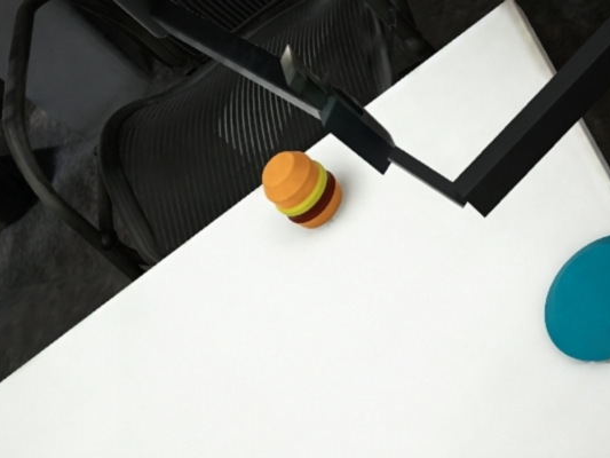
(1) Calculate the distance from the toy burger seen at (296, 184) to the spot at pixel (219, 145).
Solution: 0.859 meters.
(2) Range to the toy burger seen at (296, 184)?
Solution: 1.086 meters.
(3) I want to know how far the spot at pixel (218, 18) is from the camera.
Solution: 2.144 meters.
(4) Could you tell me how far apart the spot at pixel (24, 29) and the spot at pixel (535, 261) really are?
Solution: 1.277 meters.
